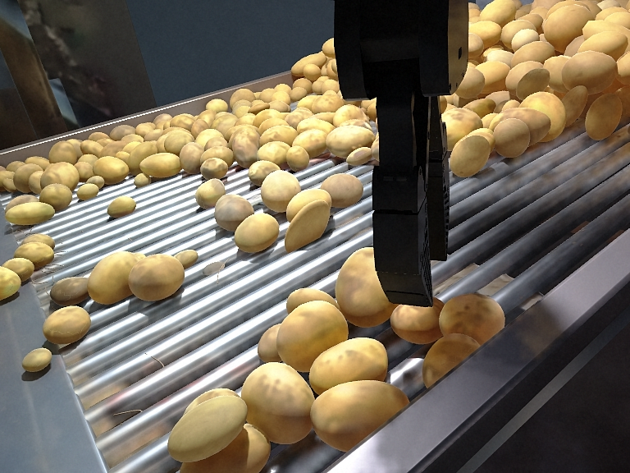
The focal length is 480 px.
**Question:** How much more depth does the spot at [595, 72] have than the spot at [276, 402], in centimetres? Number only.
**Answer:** 35.7

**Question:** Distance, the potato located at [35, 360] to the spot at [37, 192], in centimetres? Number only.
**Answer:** 53.2

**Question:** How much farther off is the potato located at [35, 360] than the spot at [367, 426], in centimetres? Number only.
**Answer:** 11.7

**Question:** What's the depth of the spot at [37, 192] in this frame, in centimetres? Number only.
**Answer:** 79.9

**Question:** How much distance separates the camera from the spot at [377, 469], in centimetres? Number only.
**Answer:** 19.2

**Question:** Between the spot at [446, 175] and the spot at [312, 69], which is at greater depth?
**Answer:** spot at [312, 69]

